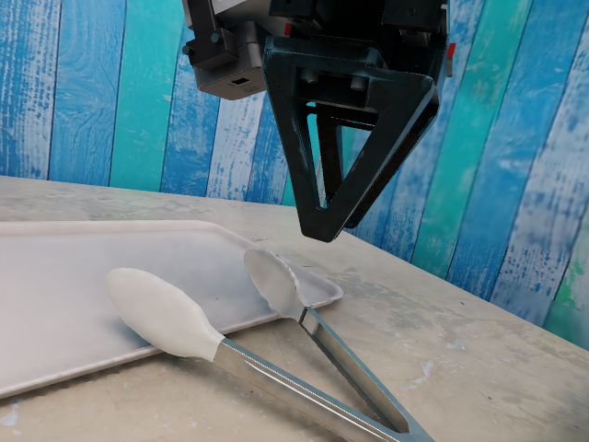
The camera sees the spot at [66, 108] at a depth of 26 inches.
From the viewpoint of this photo, the spot at [588, 368] is 15 inches away.
The camera is separated from the spot at [381, 426] by 8 inches.
